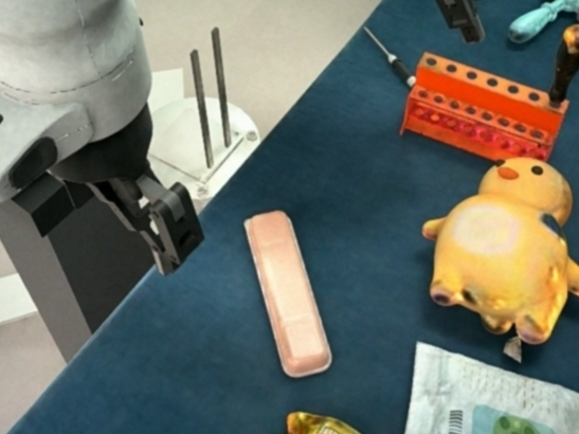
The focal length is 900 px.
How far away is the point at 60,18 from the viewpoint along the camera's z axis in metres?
0.426

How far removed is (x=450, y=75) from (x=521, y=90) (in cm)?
8.1

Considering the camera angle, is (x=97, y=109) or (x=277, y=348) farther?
(x=277, y=348)

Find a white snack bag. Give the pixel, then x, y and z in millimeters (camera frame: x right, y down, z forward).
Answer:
(457, 394), at (164, 173, 876)

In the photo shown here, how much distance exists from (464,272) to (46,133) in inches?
21.21

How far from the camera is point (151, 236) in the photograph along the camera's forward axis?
0.596m

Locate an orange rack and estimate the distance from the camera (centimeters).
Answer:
(457, 130), 106.4 centimeters

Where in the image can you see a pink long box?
(286, 292)

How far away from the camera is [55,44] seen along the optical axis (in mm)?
443

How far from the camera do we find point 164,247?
602 mm

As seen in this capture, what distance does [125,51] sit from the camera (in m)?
0.475

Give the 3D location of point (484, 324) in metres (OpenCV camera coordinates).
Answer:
(0.203, 0.112, 0.934)

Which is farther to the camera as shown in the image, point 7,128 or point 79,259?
point 79,259

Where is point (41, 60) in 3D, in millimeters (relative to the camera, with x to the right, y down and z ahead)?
(-124, -78, 451)

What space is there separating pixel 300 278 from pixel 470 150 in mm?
278

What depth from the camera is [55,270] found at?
3.809ft

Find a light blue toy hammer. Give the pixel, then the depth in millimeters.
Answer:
[519, 28], 1153 millimeters

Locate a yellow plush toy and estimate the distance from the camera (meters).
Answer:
[510,218], 0.921 meters

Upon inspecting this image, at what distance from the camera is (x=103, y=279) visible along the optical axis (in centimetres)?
123.5

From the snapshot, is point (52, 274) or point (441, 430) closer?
point (441, 430)

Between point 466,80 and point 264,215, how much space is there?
0.276m

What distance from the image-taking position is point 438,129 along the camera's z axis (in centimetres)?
109.4
